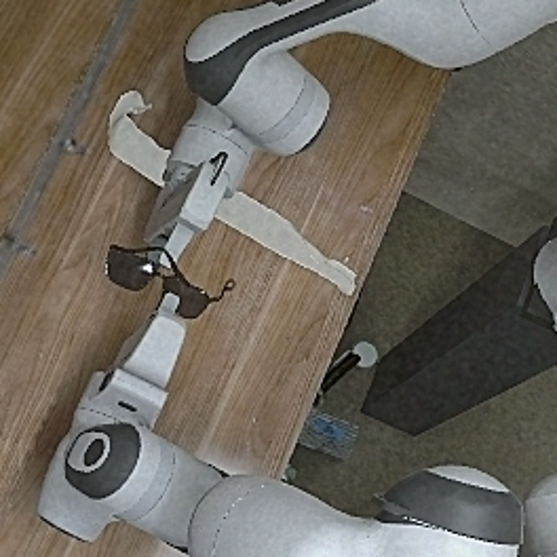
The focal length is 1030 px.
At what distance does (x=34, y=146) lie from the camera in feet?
4.808

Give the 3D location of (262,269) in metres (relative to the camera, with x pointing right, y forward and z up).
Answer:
(-0.022, 1.475, 0.012)

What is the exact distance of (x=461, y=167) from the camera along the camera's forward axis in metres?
2.346

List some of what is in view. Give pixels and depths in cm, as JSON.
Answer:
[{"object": "white bandage", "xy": [281, 235], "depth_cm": 149.5}]

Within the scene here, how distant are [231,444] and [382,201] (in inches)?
16.96

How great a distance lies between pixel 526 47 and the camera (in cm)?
192.2

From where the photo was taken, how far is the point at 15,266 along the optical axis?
1407 mm

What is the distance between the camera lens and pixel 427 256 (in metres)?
2.502

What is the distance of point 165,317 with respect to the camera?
3.654ft

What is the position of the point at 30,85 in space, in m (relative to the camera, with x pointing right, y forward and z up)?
(-0.351, 1.493, 0.271)

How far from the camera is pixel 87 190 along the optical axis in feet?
4.791

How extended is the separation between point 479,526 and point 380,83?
0.969 m

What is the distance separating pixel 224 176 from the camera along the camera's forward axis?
45.10 inches
